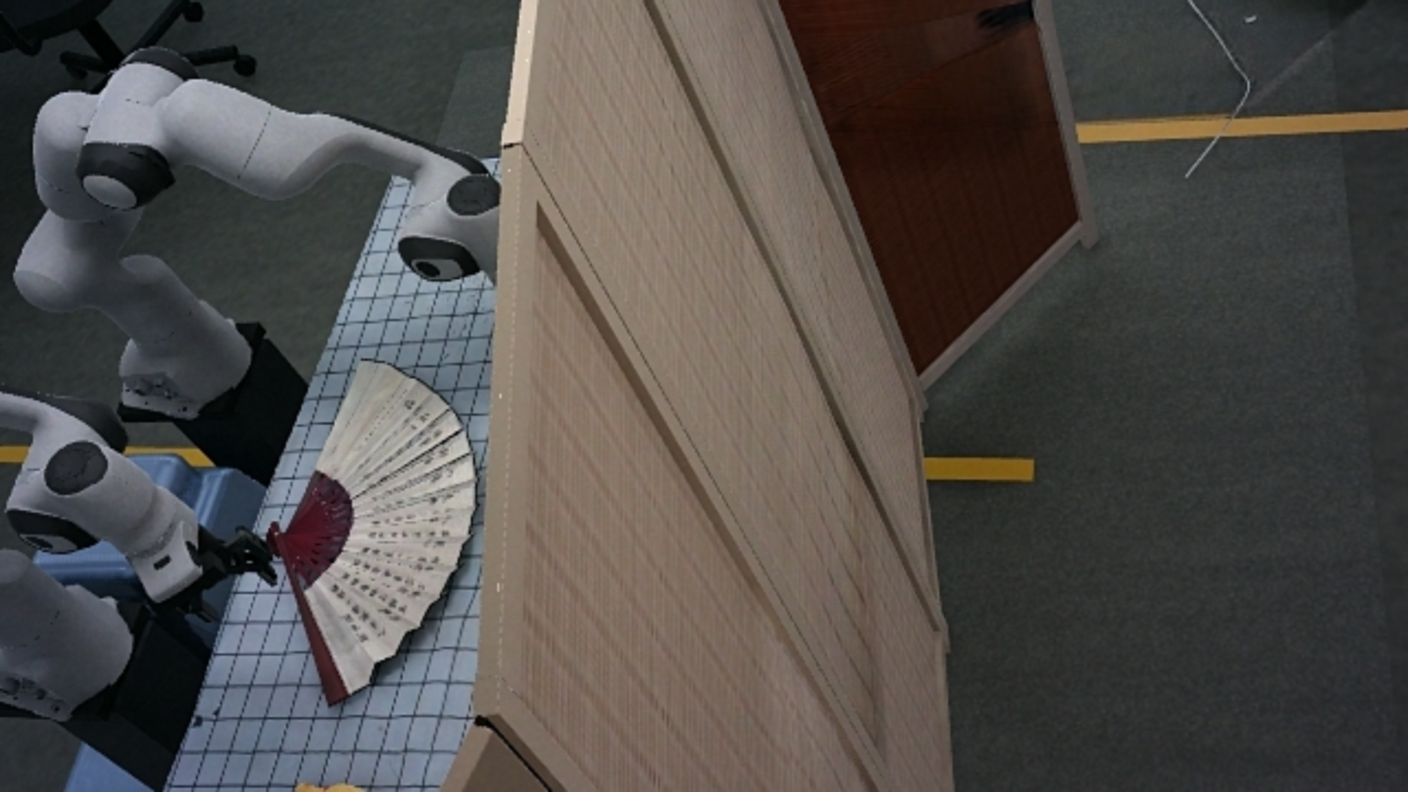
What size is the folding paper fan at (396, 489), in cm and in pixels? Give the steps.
Actual size ≈ 40.2 cm
Opposite edges: (310, 646), (446, 400)
Size in the image = √((446 − 310)² + (646 − 400)²) = 281 px
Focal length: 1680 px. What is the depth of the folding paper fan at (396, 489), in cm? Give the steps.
Distance = focal length × actual size / size in the image = 1680 × 40.2 / 281 = 240.3 cm
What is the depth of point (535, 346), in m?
1.198
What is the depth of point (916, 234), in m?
2.827
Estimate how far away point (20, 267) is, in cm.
229.4
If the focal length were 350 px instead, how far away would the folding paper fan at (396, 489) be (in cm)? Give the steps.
Distance = focal length × actual size / size in the image = 350 × 40.2 / 281 = 50.1 cm
